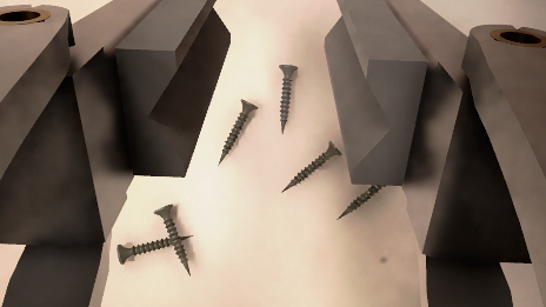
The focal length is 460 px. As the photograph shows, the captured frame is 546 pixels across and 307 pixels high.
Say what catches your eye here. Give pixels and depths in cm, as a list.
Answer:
- dark screw (179, 249): 16.7 cm

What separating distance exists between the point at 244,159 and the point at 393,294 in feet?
0.241

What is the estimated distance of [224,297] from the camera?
171 mm

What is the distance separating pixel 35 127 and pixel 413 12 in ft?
0.191

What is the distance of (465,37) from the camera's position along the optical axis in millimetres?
64

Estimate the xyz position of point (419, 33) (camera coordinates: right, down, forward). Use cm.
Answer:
(2.1, -1.7, 6.5)

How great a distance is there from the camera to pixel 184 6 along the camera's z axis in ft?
0.249

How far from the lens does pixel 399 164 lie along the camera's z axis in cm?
6.6

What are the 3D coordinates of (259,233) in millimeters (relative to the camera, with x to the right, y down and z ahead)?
(-5, 29, 172)

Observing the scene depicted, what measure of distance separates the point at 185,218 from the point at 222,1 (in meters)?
0.085

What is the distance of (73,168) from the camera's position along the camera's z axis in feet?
0.169

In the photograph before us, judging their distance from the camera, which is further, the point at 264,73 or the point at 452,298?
the point at 264,73

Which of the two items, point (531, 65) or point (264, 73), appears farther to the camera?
point (264, 73)

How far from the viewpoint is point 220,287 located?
17.1 centimetres

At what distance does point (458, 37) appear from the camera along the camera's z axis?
0.064m

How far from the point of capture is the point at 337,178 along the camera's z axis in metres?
0.173

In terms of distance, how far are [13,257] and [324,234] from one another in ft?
0.378

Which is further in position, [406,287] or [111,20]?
[406,287]
